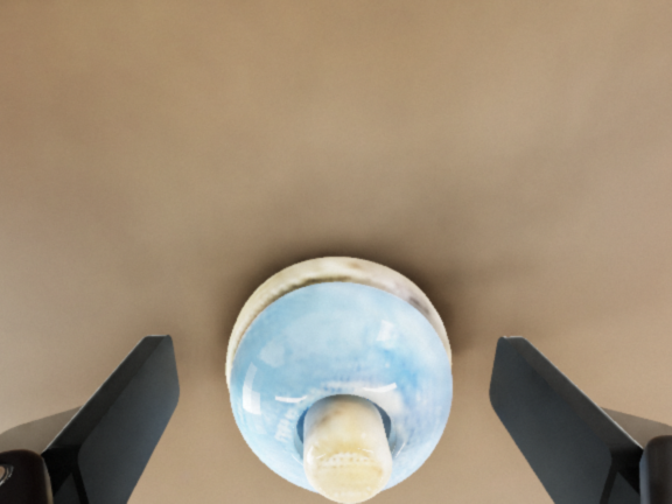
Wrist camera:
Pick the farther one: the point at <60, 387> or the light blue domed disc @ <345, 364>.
The point at <60, 387>
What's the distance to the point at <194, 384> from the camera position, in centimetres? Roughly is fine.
11 cm
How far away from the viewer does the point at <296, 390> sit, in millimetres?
76 mm
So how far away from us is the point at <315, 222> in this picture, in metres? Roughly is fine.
0.10 m
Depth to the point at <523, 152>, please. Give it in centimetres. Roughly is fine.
10 cm
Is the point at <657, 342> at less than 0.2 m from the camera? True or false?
True
